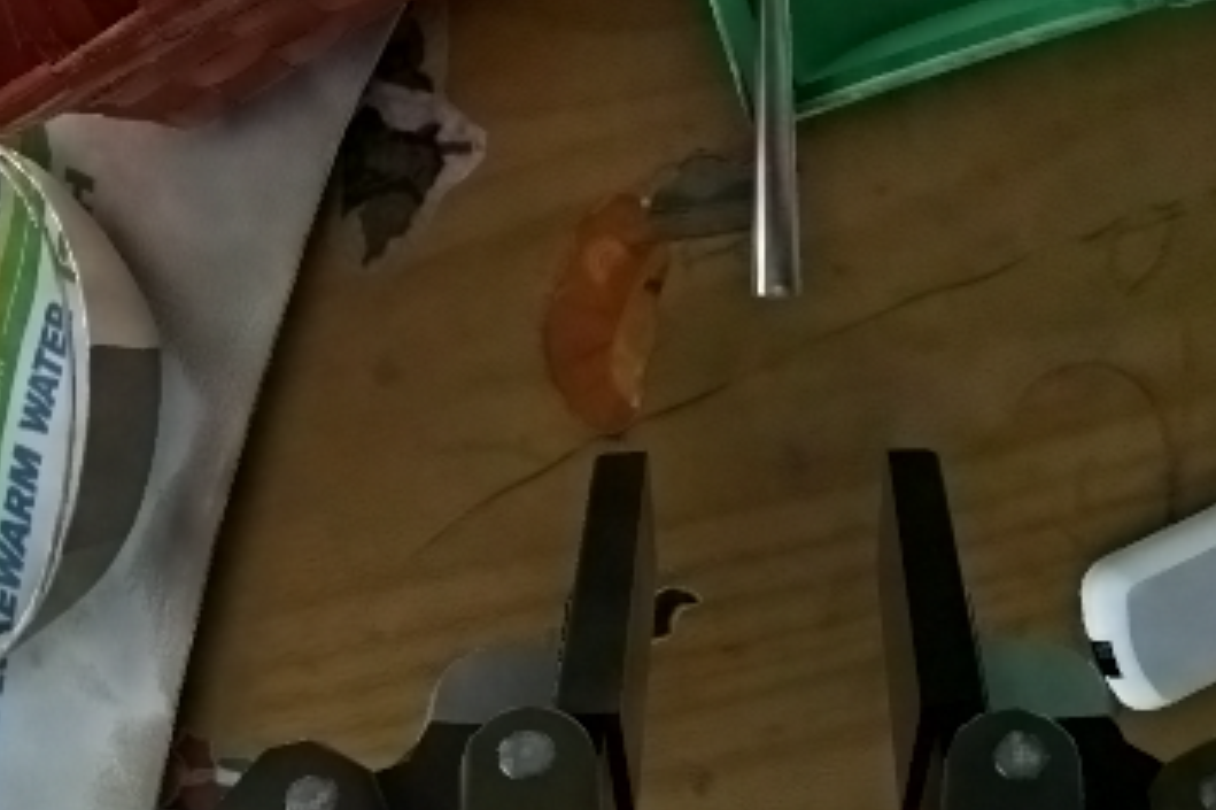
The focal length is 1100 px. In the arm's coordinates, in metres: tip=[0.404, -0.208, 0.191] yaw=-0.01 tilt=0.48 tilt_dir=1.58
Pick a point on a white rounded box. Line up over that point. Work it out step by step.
White rounded box: pixel (1138, 629)
Where the gripper would land: (766, 369)
Gap right in the picture ≈ 0.083 m
Gap up in the picture ≈ -0.055 m
Picture right, in the arm's axes = (cos(yaw), sin(yaw)) = (cos(-0.01), sin(-0.01)) = (1.000, -0.010)
Picture up, in the arm's axes = (-sin(yaw), cos(yaw)) = (0.010, 1.000)
Move = gap right × picture right + gap up × picture up = 0.083 × (1.000, -0.010) + (-0.055) × (0.010, 1.000) = (0.082, -0.056) m
Goal = tip + move = (0.404, -0.208) + (0.082, -0.056) = (0.486, -0.264) m
Length of the move = √(0.082² + (-0.056)²) = 0.099 m
Lined up before moving (within 0.02 m)? 0.099 ≥ 0.02, so no
